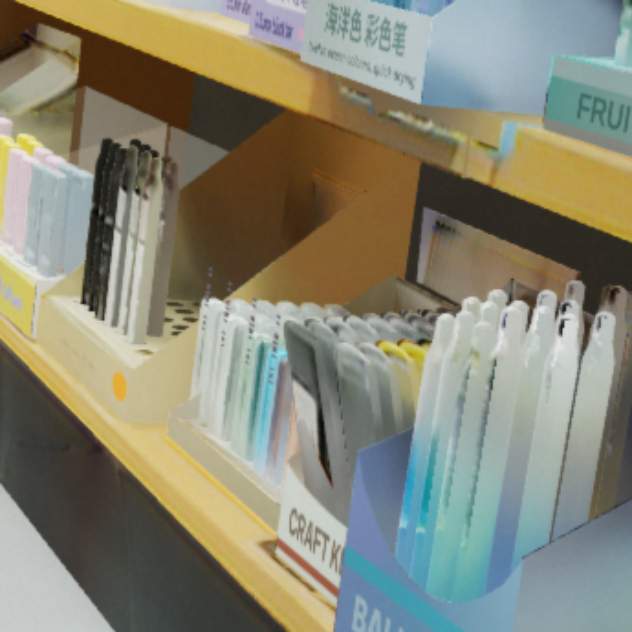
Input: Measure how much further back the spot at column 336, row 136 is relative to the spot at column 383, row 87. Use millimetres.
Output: 353 mm
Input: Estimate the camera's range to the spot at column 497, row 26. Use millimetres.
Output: 624 mm
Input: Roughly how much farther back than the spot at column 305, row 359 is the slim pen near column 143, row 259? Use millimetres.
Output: 221 mm
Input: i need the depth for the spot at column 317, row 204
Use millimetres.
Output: 1024 mm
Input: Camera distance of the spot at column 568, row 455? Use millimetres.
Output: 612 mm
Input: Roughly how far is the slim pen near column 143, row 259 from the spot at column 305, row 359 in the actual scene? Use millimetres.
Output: 241 mm
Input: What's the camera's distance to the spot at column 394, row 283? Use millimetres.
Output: 921 mm
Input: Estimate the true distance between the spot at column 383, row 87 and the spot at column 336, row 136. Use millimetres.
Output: 354 mm
